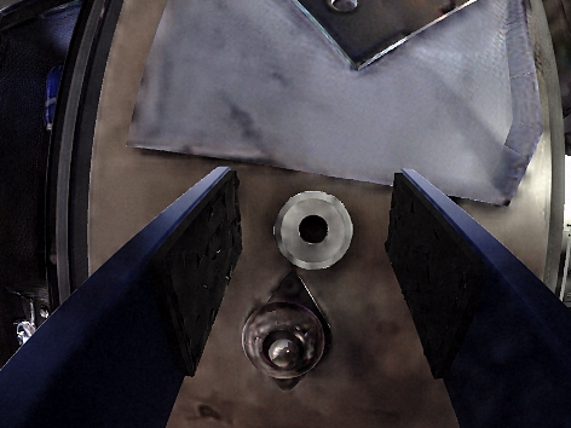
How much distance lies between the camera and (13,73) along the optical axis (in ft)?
0.62

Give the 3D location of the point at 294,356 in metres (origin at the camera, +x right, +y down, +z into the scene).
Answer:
(0.003, 0.048, 0.100)

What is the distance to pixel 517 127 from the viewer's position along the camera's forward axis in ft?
0.33

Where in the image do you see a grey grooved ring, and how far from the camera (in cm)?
(339, 233), 10.1 cm

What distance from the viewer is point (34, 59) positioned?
0.21m

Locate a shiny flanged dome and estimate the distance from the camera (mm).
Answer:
(296, 318), 105 mm

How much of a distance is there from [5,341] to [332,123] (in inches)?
12.48

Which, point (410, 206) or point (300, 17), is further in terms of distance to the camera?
point (300, 17)

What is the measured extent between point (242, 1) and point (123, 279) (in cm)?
12.1

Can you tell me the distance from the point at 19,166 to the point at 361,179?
0.953 ft

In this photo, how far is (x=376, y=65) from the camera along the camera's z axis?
4.25 inches

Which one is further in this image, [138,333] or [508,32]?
[508,32]

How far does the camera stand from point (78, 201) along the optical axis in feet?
0.47

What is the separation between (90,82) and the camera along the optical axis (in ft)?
0.47

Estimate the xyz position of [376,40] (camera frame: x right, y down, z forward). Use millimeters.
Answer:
(33, -65, 103)

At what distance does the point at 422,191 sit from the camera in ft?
0.22

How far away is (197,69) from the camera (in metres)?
0.11

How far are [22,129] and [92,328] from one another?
30.0 cm

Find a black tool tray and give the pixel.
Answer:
(9, 202)

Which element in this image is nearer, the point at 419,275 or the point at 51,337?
the point at 51,337
